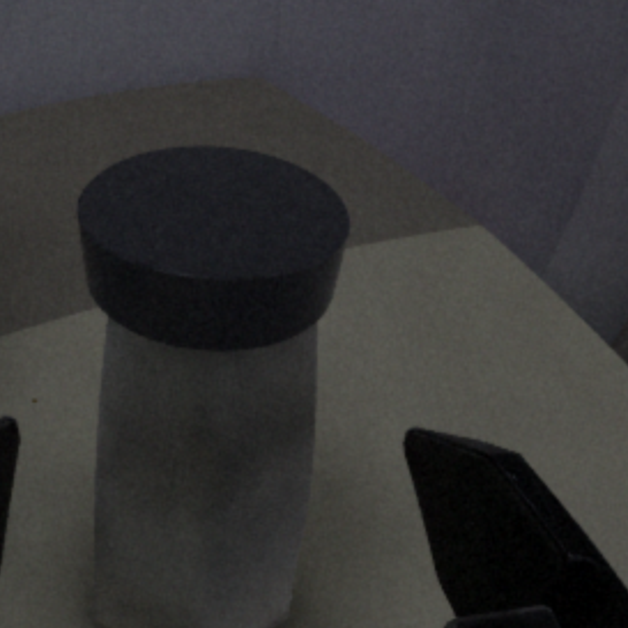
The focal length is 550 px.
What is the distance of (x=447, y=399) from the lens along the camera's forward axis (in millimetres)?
299

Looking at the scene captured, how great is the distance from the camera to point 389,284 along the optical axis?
36.9 cm

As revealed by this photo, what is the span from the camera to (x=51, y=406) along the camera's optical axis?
0.24m

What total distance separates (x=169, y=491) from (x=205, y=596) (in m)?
0.04

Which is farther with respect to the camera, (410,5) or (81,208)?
(410,5)

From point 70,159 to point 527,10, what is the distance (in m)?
0.88

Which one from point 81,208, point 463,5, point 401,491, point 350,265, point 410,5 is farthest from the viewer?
point 463,5

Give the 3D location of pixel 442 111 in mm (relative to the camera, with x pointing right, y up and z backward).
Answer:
(243, 363, -935)

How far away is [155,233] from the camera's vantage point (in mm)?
84

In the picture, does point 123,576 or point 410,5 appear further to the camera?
point 410,5

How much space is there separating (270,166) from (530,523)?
7.9 cm

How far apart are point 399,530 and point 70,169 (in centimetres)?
38.3

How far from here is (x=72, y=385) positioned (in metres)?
0.25

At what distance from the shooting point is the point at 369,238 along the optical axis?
1.344ft

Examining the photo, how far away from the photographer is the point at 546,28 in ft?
3.08

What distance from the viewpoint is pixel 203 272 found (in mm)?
78

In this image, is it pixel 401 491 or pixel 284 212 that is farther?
pixel 401 491

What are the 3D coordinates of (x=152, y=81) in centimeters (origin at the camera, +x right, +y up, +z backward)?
(-17.7, 29.4, -62.0)

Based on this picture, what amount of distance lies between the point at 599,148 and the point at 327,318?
1.34 metres

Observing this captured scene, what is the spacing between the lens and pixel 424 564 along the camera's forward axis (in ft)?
0.72

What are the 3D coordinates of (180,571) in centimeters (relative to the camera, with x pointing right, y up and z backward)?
(-3.2, -6.5, -12.4)

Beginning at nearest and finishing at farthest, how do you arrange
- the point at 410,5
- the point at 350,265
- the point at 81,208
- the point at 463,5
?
the point at 81,208 → the point at 350,265 → the point at 410,5 → the point at 463,5

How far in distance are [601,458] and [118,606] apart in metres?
0.28
